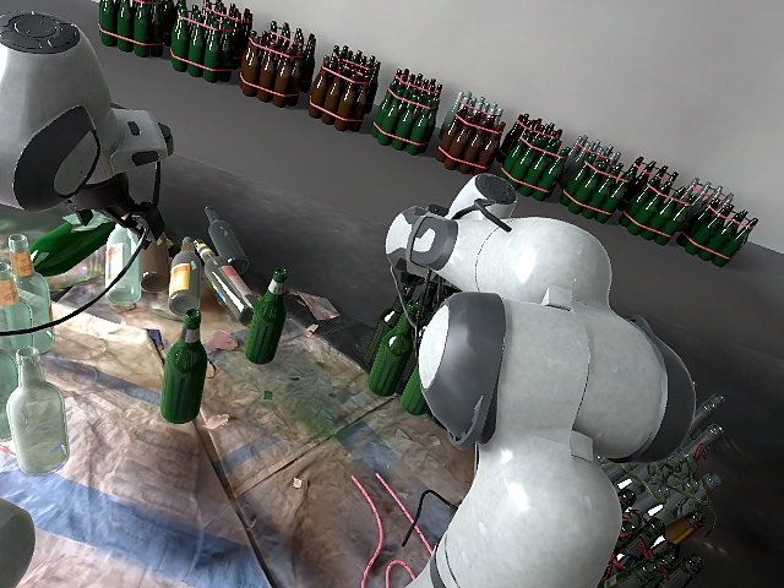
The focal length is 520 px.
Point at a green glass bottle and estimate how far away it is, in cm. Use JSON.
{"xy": [263, 332], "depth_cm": 112.3}
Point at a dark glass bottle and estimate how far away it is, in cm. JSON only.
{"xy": [221, 238], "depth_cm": 141.5}
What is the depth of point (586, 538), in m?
0.326
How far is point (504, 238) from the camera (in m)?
0.487
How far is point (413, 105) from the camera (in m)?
2.350
